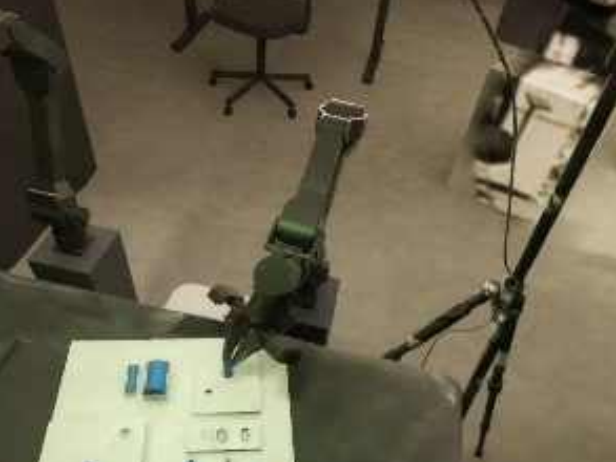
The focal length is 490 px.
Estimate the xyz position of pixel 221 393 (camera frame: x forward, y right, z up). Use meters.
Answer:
(0.783, -0.146, -0.280)

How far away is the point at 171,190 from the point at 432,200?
1.281 metres

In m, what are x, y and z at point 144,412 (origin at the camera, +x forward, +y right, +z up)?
(0.752, -0.270, -0.303)

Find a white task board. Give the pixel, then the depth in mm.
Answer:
(133, 423), 722 mm

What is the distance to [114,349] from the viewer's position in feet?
2.759

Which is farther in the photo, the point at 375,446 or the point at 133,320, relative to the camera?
the point at 133,320

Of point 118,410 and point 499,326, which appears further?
point 499,326

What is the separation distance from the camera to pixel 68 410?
0.741 m

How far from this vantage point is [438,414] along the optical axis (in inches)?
31.74

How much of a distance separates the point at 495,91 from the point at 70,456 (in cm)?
217.4

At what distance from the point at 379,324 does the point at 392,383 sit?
3.533 feet

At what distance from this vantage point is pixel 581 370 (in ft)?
5.989

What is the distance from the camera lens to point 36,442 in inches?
27.62

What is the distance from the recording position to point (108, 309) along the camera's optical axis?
3.001ft

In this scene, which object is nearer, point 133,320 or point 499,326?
point 499,326

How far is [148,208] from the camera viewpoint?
7.606 ft

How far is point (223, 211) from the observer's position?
2.354 metres

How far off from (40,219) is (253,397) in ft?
1.778
